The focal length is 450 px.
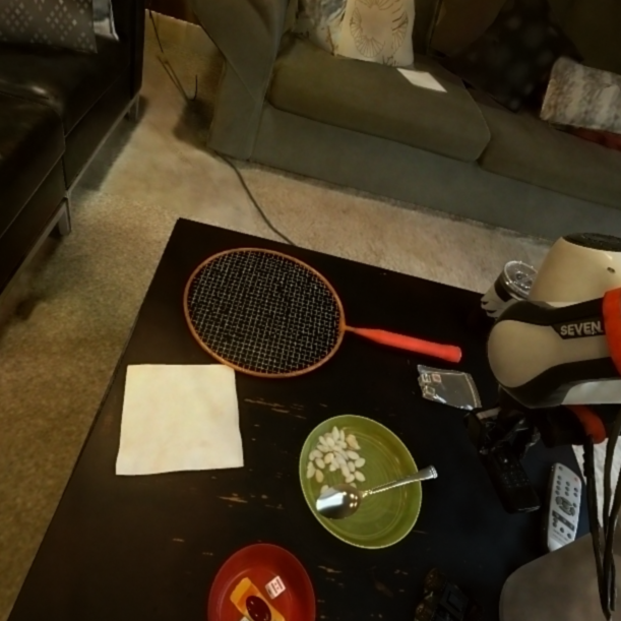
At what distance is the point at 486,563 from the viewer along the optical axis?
66.9cm

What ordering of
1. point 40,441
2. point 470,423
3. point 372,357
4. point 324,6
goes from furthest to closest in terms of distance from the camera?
point 324,6, point 40,441, point 372,357, point 470,423

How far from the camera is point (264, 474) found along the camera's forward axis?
0.65 metres

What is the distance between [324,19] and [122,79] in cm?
73.3

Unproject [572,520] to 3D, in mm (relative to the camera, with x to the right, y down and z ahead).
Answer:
(396, 317, 726)

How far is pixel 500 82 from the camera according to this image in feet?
6.03

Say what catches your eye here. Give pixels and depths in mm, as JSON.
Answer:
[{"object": "black remote", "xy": [520, 498], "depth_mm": 644}, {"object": "green plate", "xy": [383, 454], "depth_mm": 723}, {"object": "white napkin", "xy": [175, 427], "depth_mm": 652}, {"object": "silver spoon", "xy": [342, 502], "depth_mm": 655}, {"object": "remote control", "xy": [559, 521], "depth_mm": 717}]

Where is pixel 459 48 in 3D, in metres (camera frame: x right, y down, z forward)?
(0.636, -1.120, 1.897)

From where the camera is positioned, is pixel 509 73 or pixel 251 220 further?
pixel 509 73

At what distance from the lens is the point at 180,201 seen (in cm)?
153.8

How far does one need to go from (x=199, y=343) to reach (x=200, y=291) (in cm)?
11.8

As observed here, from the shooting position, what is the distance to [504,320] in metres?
0.44

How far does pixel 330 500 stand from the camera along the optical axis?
0.65 meters

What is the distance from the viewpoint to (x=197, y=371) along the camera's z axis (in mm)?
716

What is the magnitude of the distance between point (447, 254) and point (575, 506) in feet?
3.85

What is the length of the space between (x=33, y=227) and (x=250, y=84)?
2.797 feet

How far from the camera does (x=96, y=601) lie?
512 millimetres
